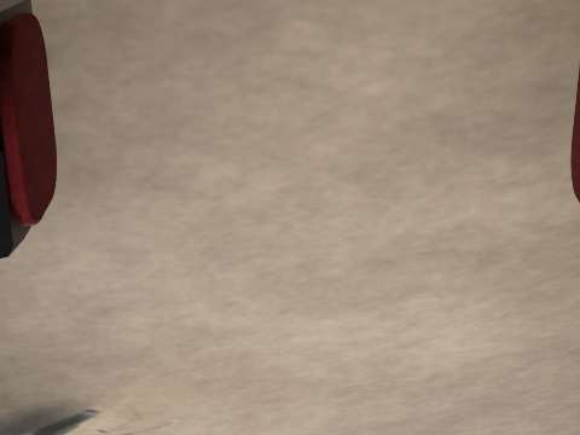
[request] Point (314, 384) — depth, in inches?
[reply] Approximately 32.5 in.
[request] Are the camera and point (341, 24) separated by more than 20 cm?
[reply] Yes.
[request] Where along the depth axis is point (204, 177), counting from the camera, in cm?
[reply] Approximately 46.9 cm.
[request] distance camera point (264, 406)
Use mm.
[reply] Approximately 857 mm.
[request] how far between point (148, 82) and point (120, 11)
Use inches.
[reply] Approximately 1.9 in.
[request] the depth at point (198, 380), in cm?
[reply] Approximately 75.5 cm.
